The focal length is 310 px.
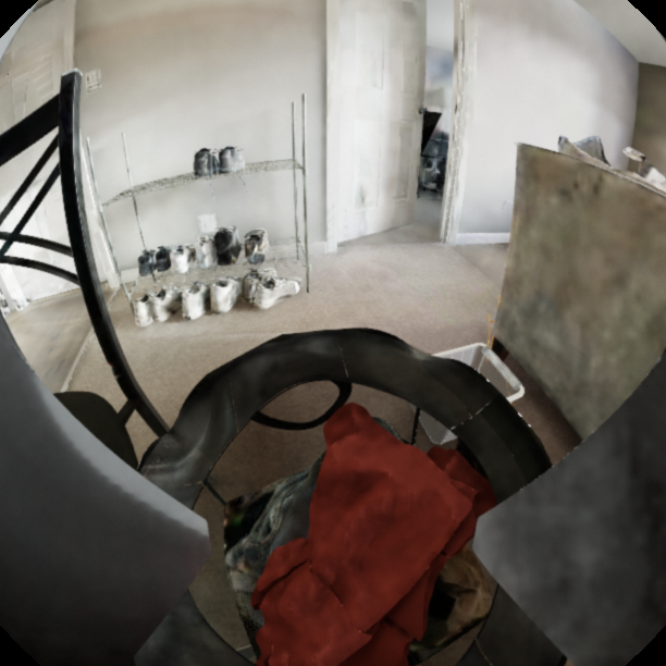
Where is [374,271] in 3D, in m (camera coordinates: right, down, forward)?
(0.231, -0.338, 1.651)

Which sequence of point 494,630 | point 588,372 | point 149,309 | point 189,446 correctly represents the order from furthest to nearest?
point 149,309 > point 588,372 > point 189,446 > point 494,630

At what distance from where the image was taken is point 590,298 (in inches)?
21.45

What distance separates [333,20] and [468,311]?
1.670 meters

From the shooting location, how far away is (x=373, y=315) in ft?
4.345

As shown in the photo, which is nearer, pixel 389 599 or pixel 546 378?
pixel 389 599

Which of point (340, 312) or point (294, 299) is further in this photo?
point (294, 299)

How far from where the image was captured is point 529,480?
17.8cm

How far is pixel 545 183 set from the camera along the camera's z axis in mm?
563

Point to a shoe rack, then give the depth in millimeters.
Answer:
(304, 124), 980 millimeters

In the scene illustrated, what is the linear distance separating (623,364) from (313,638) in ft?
2.534

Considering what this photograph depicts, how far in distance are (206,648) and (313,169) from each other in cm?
180.6

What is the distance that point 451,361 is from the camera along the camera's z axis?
1.004ft

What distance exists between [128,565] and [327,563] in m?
0.234

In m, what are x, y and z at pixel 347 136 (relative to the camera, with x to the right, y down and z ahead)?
(0.088, -1.175, 1.569)

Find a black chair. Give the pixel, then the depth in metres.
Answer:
(108, 419), 0.322 metres

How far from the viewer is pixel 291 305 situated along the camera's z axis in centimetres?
138.8

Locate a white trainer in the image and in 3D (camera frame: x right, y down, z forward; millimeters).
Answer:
(185, 260), at (-737, -361, 1378)

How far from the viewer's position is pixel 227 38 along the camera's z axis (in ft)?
3.162

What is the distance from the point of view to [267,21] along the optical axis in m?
0.942
